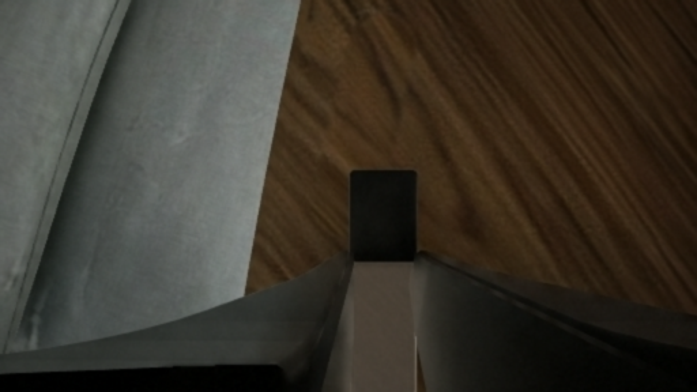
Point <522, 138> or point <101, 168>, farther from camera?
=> point <101, 168>
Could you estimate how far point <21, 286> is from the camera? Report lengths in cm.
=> 42.6 cm
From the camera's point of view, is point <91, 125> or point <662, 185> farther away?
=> point <91, 125>
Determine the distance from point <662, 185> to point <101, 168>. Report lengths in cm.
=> 52.4 cm
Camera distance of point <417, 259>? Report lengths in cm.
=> 8.6 cm
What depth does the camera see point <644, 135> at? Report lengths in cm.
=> 16.9 cm
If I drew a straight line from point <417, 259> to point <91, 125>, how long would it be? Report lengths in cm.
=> 53.8 cm
